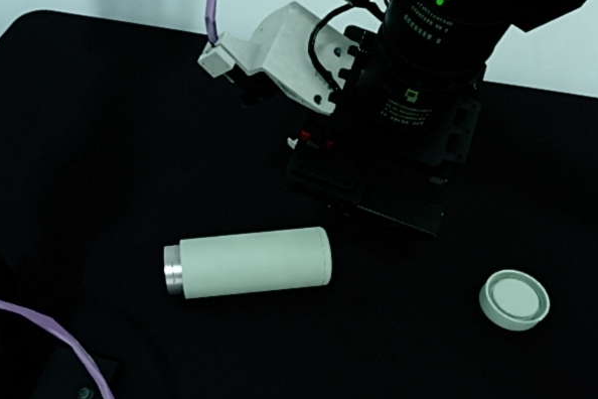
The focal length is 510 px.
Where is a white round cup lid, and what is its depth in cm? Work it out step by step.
Location: (519, 300)
Edge pixels: (492, 321), (535, 279)
Apparent size = sqrt((535 - 492)^2 + (321 - 279)^2) = 60 px
True size: about 6.4 cm
Depth = focal length * true size / apparent size = 510 * 6.4 / 60 = 54.4 cm
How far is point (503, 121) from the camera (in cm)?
67.9
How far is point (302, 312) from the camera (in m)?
0.525
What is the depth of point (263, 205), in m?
0.606
